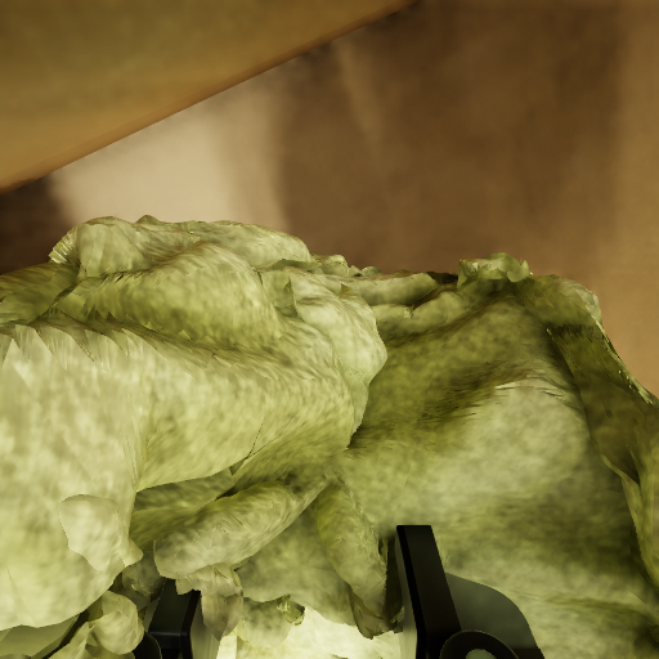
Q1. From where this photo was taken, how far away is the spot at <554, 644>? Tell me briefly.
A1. Relative to the camera, the spot at <554, 644> sits at a depth of 9.7 cm.

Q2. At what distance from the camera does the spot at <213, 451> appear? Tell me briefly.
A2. The spot at <213, 451> lies at roughly 6.5 cm from the camera.

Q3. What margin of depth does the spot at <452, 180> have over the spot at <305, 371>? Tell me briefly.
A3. In this image, the spot at <452, 180> is behind the spot at <305, 371> by roughly 9.4 cm.

